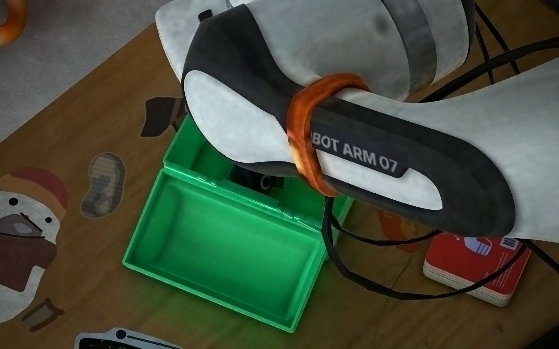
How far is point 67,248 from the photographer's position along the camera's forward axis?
135.6 cm

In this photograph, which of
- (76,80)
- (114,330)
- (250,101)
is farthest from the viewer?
(76,80)

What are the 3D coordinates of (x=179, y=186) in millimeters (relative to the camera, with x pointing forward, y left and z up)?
(1337, 74, -9)

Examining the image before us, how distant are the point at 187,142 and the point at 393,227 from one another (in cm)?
17.1

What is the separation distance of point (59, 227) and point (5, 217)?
1.66 inches

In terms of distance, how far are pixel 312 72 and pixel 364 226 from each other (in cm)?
38.8

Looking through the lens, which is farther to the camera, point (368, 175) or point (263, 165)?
point (263, 165)

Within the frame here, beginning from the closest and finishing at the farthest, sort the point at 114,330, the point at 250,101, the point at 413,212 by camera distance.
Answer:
1. the point at 413,212
2. the point at 250,101
3. the point at 114,330

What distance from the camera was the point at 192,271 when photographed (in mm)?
1347

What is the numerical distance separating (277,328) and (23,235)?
206mm

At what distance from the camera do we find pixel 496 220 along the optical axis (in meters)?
0.90

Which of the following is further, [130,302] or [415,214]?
[130,302]

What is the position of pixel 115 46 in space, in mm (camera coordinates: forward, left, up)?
(2084, 190, 149)

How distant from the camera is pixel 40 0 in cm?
211.1

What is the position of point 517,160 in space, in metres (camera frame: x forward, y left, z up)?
(0.887, -0.118, 0.007)

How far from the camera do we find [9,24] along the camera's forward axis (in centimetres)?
201.1

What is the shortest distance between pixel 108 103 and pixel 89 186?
78 millimetres

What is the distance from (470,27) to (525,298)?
34.6 cm

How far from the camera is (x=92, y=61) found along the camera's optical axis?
81.53 inches

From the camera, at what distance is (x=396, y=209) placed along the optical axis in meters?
0.95

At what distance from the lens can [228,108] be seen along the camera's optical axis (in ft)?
3.34

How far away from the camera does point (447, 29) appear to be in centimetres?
105.4
